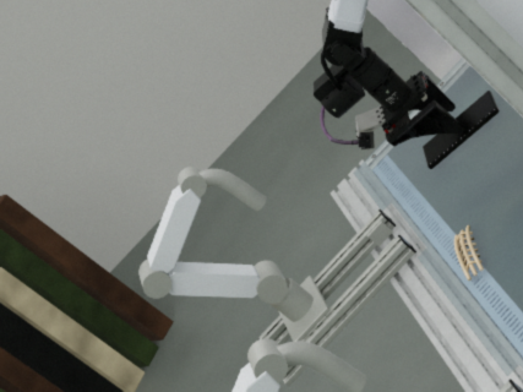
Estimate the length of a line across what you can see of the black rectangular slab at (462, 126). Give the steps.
Actual size: about 15.8 cm
Endpoints: (425, 159), (494, 100)
Apparent size = sqrt((494 - 425)^2 + (159 - 100)^2) = 91 px
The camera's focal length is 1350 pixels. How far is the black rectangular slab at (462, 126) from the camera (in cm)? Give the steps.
Distance from the camera = focal length * actual size / apparent size = 1350 * 15.8 / 91 = 234.4 cm
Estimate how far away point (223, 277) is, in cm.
215.8
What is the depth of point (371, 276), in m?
2.162
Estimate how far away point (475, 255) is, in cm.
200.9
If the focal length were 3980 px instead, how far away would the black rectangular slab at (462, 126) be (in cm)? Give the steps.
Distance from the camera = focal length * actual size / apparent size = 3980 * 15.8 / 91 = 691.0 cm
